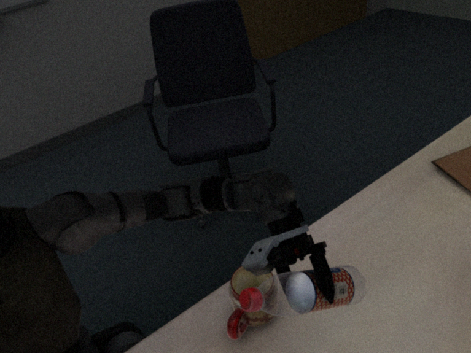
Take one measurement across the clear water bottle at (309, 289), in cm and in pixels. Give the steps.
Actual size ≈ 6.2 cm
Edge pixels: (307, 270), (313, 312)
Apparent size = √((313 - 307)² + (312 - 270)²) = 42 px
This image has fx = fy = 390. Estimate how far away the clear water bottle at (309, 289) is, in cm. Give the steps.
Depth = focal length × actual size / apparent size = 390 × 6.2 / 42 = 57.6 cm
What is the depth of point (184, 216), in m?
0.678
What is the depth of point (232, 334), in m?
0.689
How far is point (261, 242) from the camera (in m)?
0.578
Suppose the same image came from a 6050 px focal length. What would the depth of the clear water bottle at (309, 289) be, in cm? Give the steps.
Depth = focal length × actual size / apparent size = 6050 × 6.2 / 42 = 893.1 cm
